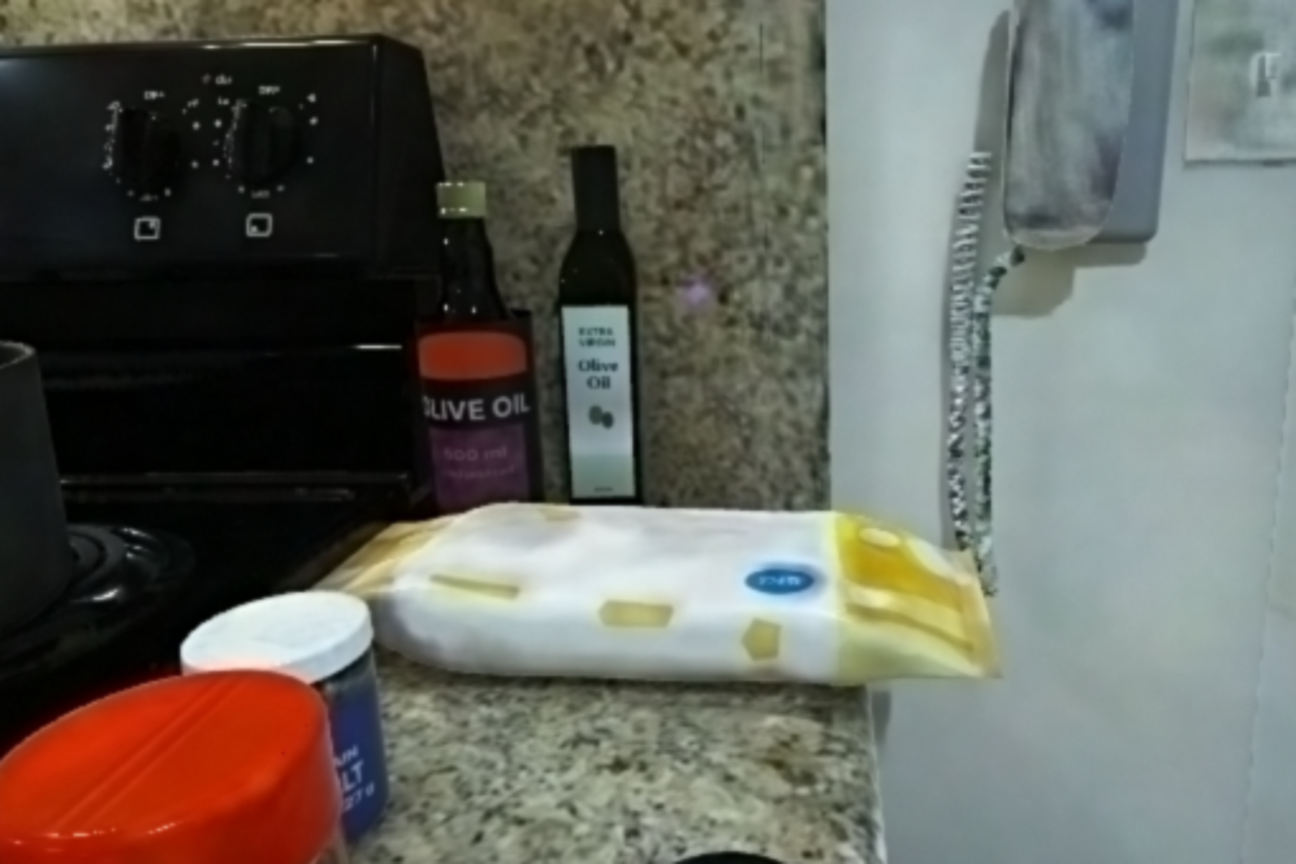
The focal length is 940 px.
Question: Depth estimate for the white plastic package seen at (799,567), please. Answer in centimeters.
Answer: Approximately 47.7 centimeters.

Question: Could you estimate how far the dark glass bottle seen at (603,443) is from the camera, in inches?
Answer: I'd estimate 24.6 inches.

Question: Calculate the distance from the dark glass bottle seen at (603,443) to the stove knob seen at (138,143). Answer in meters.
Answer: Looks like 0.333 meters.

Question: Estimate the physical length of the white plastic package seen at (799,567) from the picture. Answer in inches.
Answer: About 14.0 inches.

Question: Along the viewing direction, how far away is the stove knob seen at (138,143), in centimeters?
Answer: Looks like 56.8 centimeters.

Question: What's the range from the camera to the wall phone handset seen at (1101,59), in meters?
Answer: The depth is 0.571 meters.

